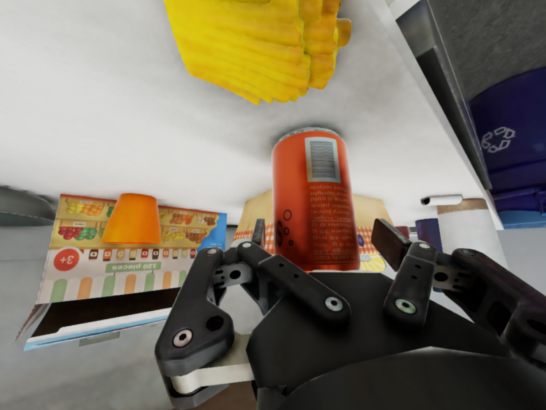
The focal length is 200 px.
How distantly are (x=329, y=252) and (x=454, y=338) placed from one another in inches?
2.65

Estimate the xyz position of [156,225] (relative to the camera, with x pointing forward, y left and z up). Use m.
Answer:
(0.326, 0.190, -0.033)

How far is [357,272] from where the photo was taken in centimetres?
9.5

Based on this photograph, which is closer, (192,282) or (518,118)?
(192,282)

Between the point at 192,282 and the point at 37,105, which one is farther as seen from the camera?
the point at 37,105

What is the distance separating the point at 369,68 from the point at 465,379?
0.126 meters

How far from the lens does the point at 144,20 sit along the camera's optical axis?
0.269 ft

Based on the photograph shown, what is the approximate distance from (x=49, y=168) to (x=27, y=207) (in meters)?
0.140

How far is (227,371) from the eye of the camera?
0.208 feet

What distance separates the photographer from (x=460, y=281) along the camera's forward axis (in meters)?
0.103

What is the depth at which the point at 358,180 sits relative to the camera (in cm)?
27.3

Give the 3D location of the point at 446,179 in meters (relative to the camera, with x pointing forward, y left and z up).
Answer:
(0.274, -0.243, 0.035)

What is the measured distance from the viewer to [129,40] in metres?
0.090

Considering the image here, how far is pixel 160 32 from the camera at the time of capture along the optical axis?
8.6 centimetres

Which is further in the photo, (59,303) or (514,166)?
(514,166)

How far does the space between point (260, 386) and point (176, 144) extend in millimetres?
178

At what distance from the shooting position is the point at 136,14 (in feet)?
0.262
